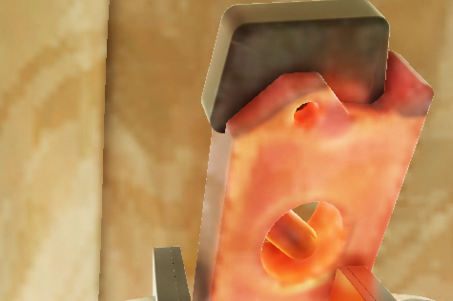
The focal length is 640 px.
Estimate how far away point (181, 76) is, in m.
0.220
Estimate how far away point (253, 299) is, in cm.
15.8
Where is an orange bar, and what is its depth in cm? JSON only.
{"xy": [290, 81], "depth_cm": 12.4}
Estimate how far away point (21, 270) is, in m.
0.177
